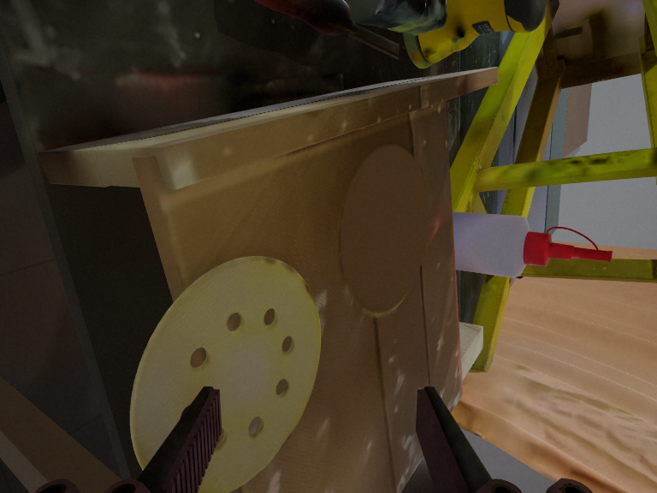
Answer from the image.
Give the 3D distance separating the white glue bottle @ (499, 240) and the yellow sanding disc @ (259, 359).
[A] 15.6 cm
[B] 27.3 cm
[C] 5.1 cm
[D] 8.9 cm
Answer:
B
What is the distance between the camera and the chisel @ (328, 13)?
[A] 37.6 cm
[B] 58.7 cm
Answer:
A
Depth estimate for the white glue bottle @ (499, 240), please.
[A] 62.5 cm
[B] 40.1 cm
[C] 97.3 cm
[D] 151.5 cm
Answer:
B
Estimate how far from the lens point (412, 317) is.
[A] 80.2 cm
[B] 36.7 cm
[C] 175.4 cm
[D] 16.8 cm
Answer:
B
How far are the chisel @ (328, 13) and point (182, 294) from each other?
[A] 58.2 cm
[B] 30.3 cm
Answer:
B
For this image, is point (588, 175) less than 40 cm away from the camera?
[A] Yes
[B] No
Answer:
B
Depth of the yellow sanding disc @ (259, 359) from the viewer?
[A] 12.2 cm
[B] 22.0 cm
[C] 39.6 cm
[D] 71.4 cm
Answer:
B
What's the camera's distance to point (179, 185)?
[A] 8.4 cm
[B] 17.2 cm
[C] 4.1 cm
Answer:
B
